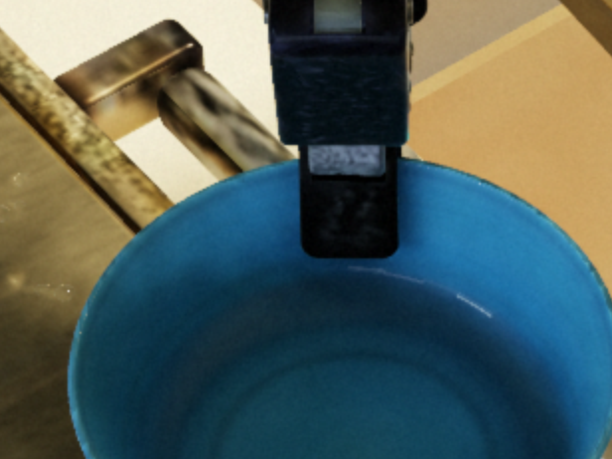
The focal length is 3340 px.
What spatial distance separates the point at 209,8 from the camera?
123.8 cm

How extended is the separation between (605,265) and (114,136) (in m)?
1.520

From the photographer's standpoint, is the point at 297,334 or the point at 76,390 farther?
the point at 297,334

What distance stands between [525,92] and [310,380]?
1758mm

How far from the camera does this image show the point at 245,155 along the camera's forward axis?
0.857 meters

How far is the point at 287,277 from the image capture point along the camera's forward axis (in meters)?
0.754

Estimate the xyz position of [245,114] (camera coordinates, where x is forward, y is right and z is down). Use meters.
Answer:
(0.868, -0.016, -0.030)

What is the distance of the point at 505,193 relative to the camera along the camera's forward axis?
730 mm

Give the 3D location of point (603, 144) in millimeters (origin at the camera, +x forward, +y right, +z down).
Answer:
(2454, 218, -63)

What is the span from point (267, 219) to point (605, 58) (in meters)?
1.787

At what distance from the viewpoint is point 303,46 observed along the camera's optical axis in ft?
2.140

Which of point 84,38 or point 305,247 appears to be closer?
point 305,247

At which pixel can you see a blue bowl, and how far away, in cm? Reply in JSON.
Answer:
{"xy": [342, 454], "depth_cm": 73.3}

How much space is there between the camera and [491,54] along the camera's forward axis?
2.520 meters

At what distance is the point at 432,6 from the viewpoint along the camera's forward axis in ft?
8.044

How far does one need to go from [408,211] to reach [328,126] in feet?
0.197

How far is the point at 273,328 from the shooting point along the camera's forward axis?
753 mm
